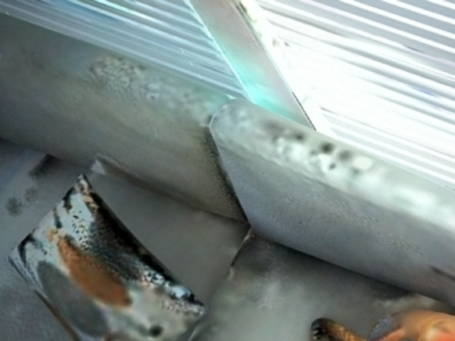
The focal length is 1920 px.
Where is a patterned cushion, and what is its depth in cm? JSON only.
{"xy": [107, 296], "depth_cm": 424.7}
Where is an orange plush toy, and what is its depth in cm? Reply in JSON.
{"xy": [425, 336], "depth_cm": 382.2}
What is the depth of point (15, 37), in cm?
438.0
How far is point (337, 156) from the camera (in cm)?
395.5
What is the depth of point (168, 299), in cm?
421.4
